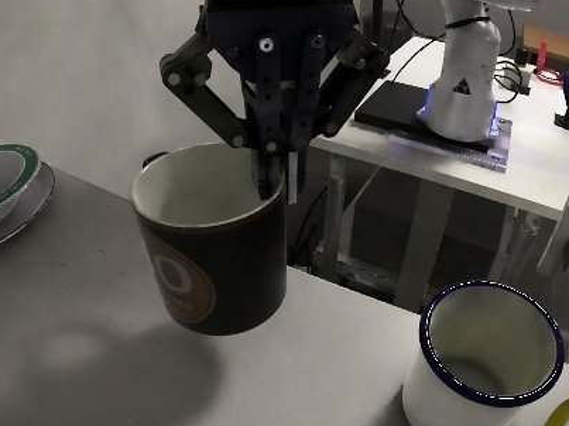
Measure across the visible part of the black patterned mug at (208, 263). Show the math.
Physical size ~ 12.4 cm
Edge pixels: (208, 142), (208, 335)
Size in pixels = 335 - 142 = 193 px
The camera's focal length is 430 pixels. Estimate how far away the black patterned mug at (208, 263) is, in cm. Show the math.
Depth = focal length * physical size / size in pixels = 430 * 12.4 / 193 = 27.6 cm
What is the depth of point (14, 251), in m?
0.39
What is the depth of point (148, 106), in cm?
140.1
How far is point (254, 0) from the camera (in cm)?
19.0
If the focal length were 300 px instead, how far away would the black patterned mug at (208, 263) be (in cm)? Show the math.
Depth = focal length * physical size / size in pixels = 300 * 12.4 / 193 = 19.3 cm
